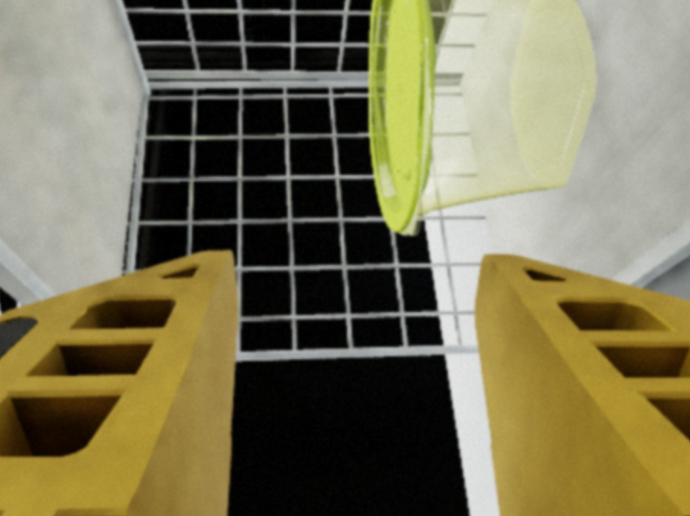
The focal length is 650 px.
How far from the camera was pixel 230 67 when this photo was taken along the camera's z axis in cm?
134.1

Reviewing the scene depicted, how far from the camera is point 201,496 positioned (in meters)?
0.077

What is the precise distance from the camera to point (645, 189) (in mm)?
186

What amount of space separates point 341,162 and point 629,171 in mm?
1160

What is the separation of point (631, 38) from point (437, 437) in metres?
1.021

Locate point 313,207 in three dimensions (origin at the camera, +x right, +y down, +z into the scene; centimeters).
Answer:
(-6.7, -11.2, 132.1)

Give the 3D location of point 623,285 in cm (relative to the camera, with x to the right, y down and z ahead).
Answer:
(3.8, 0.3, 9.2)

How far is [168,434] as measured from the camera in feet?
0.196

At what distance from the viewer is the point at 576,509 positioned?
6.9cm

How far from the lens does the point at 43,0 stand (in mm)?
193

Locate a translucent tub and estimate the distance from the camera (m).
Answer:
(485, 137), 0.205 m

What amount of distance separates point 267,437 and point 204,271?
106.0 centimetres

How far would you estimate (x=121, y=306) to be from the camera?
0.085 m

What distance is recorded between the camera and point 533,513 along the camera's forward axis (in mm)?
83
